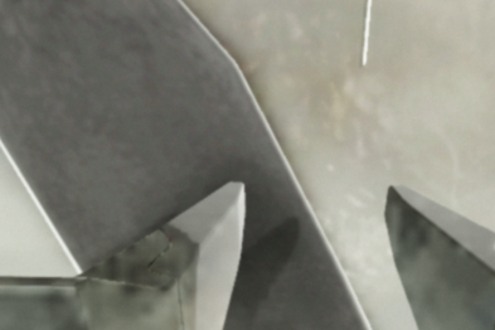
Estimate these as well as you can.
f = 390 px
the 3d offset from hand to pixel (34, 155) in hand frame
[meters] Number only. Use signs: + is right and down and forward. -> [-0.093, -0.003, 0.025]
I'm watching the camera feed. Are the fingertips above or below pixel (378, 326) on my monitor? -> above
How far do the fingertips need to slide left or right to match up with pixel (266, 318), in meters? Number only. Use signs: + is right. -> -0.016
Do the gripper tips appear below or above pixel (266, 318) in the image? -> above
